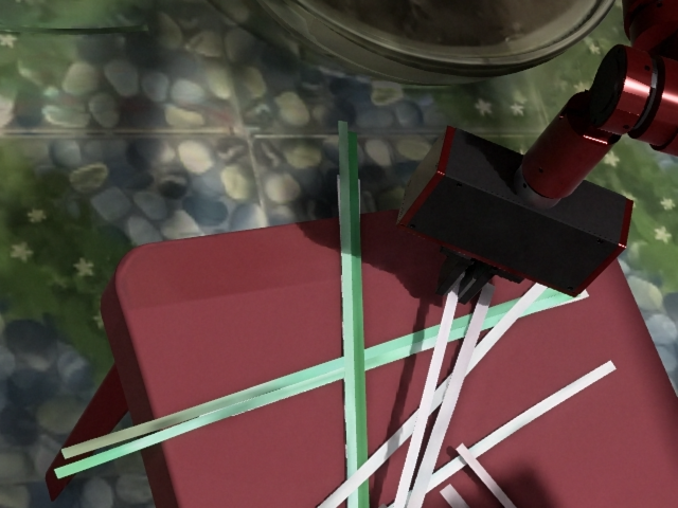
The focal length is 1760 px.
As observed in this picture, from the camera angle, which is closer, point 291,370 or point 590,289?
point 291,370

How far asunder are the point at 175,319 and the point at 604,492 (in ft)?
1.191

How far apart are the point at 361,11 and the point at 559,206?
0.796 metres

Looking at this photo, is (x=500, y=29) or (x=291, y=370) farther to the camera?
(x=500, y=29)

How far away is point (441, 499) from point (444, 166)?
262mm

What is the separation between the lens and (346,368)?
135.4cm

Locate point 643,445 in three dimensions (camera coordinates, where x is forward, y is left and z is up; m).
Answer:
(1.416, -0.245, -0.154)

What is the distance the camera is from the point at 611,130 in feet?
3.772

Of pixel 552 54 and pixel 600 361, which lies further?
pixel 552 54

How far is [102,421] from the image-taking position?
1573 millimetres

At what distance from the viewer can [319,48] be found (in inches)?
81.43

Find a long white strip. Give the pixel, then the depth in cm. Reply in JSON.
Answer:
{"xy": [403, 493], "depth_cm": 128.5}

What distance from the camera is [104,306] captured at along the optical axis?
4.449 ft

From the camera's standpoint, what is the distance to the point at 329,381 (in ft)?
4.409

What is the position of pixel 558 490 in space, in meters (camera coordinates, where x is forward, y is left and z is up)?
(1.369, -0.171, -0.184)

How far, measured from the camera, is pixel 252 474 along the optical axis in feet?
4.228

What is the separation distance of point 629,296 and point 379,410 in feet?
0.869

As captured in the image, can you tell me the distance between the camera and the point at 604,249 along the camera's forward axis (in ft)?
4.163
